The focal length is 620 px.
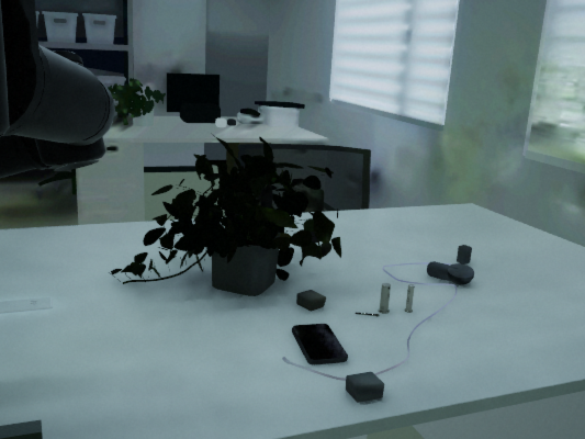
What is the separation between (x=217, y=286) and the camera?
1.443 m

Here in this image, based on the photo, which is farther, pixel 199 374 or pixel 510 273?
pixel 510 273

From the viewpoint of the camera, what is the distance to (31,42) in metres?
0.482

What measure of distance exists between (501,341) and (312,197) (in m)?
1.075

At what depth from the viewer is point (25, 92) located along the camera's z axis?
483 mm

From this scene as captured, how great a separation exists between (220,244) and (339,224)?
824 mm

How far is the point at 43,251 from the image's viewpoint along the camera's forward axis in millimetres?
1632

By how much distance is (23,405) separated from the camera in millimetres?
954

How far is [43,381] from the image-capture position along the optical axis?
3.360ft

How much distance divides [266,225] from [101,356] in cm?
43.0

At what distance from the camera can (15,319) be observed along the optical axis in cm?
123.7

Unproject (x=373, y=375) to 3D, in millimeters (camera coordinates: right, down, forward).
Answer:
(138, 266, 1050)

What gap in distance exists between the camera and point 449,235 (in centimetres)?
199.2

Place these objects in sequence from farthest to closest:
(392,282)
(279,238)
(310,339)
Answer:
(392,282)
(279,238)
(310,339)

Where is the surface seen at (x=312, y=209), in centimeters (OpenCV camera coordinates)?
(7.2, -3.8, 223.9)

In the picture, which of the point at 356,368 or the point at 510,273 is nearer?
the point at 356,368

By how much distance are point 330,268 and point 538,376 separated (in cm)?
62.6
